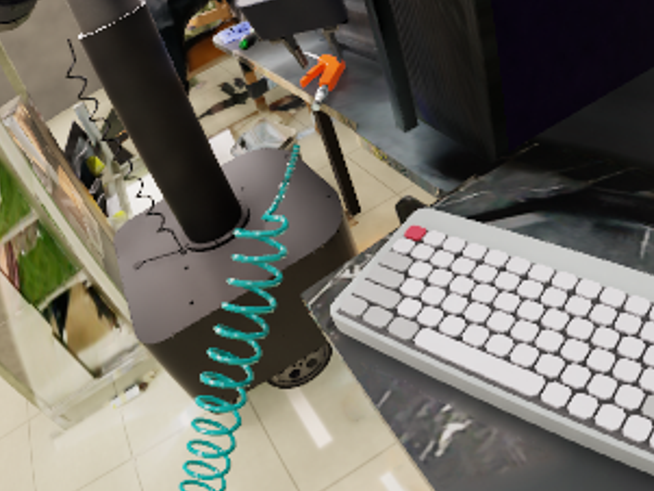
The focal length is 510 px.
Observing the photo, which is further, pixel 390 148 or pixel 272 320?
pixel 272 320

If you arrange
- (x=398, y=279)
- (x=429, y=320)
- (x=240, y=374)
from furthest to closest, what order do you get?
(x=240, y=374) > (x=398, y=279) > (x=429, y=320)

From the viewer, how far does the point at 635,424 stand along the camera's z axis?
0.251 metres

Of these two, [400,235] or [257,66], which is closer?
[400,235]

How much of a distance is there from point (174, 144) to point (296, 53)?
367 millimetres

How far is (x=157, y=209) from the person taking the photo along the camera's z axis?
1.448 meters

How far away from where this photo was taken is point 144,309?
113.0 cm

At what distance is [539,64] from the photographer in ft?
1.726

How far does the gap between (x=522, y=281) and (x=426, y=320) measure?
3.16 inches

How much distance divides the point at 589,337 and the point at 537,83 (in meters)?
0.350

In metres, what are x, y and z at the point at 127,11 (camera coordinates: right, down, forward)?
(-0.400, -0.456, 0.878)

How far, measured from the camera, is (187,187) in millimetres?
1117

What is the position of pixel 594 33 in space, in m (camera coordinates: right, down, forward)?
(0.327, -0.268, 0.534)

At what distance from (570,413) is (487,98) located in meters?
0.369

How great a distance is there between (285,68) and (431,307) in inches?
31.85

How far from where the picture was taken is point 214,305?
1.068 metres

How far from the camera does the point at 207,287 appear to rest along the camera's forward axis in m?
1.117

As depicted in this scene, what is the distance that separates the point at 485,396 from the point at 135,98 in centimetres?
90.9

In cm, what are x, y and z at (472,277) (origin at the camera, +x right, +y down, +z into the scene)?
(11.3, 2.4, 38.3)

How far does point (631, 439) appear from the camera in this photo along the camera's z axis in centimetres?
24.9

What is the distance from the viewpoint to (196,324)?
105.3cm

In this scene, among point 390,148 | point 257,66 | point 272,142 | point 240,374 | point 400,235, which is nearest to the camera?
point 400,235
